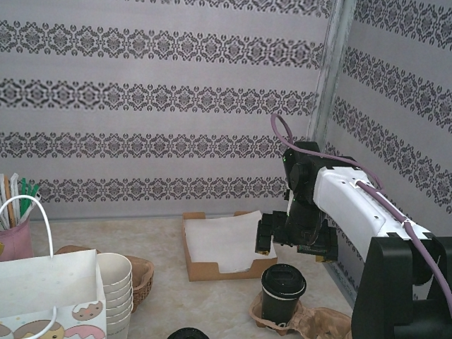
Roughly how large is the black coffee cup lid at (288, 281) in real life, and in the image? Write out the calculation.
Actual span ~ 9.2 cm
Endpoints: (261, 281), (305, 281)
Span in the image = 305 - 261 = 44 px
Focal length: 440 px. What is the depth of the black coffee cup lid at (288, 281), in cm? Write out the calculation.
Distance from the camera = focal length * actual span / span in the image = 440 * 9.2 / 44 = 92.0 cm
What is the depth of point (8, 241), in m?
0.877
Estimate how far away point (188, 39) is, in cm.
108.0
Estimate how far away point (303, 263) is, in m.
1.122
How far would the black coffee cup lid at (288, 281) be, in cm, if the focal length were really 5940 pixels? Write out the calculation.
Distance from the camera = focal length * actual span / span in the image = 5940 * 9.2 / 44 = 1242.0 cm
